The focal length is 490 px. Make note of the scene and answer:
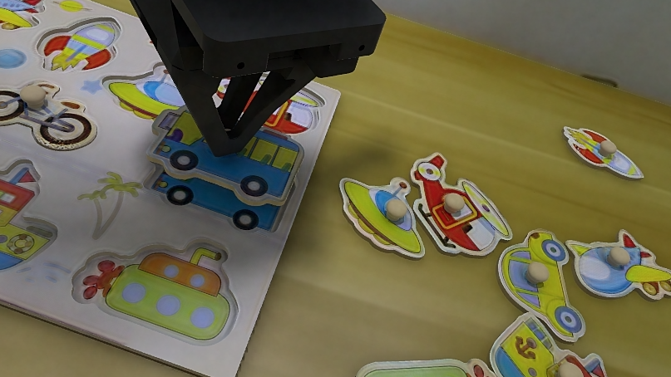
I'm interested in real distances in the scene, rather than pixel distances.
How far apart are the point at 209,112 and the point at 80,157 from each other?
98mm

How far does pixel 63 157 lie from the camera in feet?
0.824

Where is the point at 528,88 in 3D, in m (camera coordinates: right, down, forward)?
(0.165, -0.086, 0.416)

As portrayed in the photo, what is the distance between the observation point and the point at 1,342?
0.194 meters

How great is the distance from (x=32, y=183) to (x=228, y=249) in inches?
4.01

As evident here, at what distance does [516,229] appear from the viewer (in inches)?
11.93

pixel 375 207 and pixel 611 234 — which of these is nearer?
pixel 375 207

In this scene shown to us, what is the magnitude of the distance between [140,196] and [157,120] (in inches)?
1.58

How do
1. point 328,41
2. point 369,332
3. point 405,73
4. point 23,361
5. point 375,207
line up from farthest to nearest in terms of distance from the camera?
point 405,73
point 375,207
point 369,332
point 23,361
point 328,41

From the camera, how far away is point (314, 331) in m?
0.228

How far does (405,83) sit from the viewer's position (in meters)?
0.378

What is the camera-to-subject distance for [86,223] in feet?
0.755

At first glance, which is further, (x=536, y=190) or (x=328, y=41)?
(x=536, y=190)

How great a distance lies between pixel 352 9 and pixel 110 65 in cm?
20.2

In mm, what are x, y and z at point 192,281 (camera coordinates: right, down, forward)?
(-66, 43, 227)

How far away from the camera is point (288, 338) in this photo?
0.223 meters

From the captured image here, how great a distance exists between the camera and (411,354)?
0.232 m

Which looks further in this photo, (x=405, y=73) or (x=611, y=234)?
(x=405, y=73)

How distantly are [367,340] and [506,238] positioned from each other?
114 millimetres

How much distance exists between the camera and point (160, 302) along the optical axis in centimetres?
21.7

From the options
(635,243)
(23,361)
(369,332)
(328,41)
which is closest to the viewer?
(328,41)

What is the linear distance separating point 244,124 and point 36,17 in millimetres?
192

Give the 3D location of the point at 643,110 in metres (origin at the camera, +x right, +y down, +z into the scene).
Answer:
(0.278, -0.071, 0.440)
